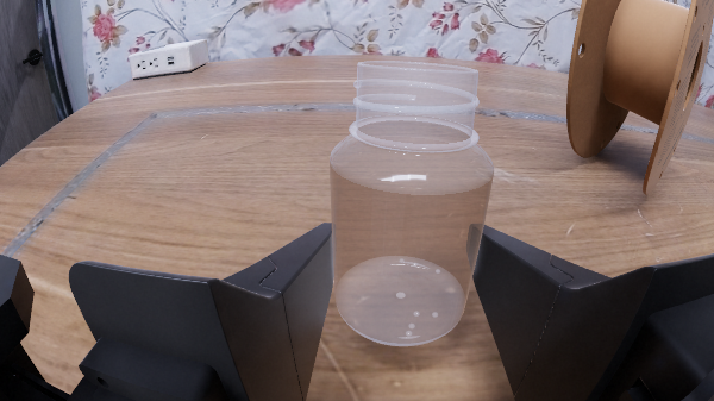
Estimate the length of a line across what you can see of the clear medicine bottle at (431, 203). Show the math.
Physical span ≈ 4.0 cm
Endpoints: (330, 203), (489, 203)
Apparent span = 489 − 330 = 159 px
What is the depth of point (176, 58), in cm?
46.4
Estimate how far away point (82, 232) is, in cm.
15.6
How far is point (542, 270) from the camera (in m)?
0.066
